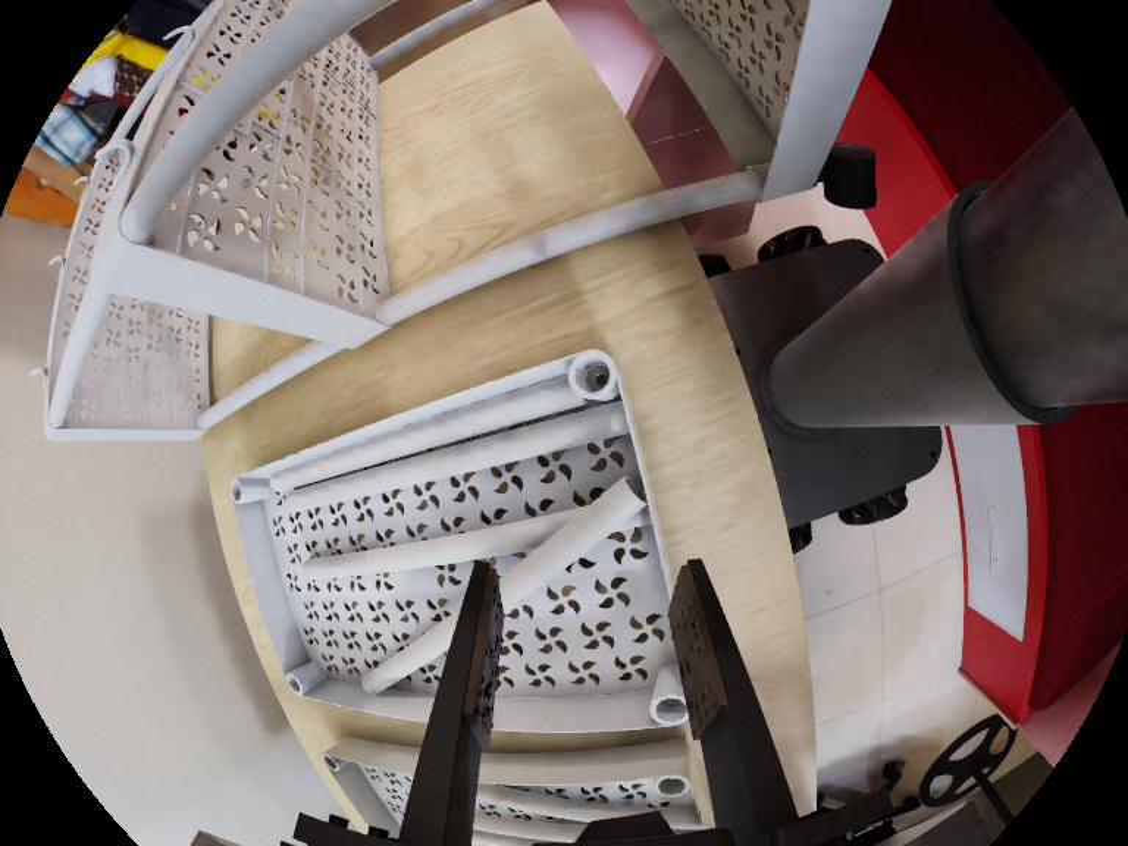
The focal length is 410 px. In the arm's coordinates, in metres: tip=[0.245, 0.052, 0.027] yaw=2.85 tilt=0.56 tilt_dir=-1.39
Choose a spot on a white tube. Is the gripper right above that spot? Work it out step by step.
White tube: pixel (514, 542)
Where the gripper would land: (627, 528)
Gap right in the image ≈ -0.059 m
Gap up in the image ≈ -0.011 m
Image right, in the arm's axes = (cos(yaw), sin(yaw)) = (cos(2.85), sin(2.85)) = (-0.958, 0.287)
Image up, in the arm's axes = (-sin(yaw), cos(yaw)) = (-0.287, -0.958)
Move = gap right × image right + gap up × image up = -0.059 × (-0.958, 0.287) + (-0.011) × (-0.287, -0.958) = (0.060, -0.006) m
Target = tip + move = (0.245, 0.052) + (0.060, -0.006) = (0.305, 0.046) m
Length of the move = √(0.060² + (-0.006)²) = 0.060 m
Lined up (within 0.02 m)? 0.060 ≥ 0.02, so no
